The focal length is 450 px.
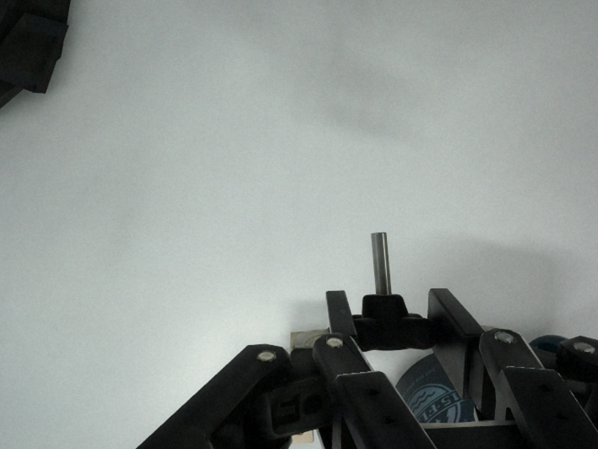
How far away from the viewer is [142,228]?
274mm

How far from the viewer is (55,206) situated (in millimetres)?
271

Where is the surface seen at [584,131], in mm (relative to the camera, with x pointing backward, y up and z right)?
(-258, 53, 164)

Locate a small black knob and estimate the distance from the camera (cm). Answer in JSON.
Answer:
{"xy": [385, 310], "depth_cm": 16.2}

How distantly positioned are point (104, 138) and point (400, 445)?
241 millimetres

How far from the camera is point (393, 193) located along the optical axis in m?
0.268

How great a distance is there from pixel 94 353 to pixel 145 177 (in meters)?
0.124

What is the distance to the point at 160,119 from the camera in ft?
0.845

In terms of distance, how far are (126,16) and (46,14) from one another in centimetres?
3.9

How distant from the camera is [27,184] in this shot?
0.268m

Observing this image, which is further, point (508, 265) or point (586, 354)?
point (508, 265)

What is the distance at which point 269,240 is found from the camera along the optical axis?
276 mm

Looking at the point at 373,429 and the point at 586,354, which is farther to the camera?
the point at 586,354

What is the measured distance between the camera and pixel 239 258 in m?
0.279

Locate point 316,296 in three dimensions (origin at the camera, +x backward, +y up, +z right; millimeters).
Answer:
(-285, -45, 11)

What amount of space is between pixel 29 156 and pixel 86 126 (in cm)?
3.9

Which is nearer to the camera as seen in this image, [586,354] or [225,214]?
[586,354]

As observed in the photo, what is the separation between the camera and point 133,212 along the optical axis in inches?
10.69
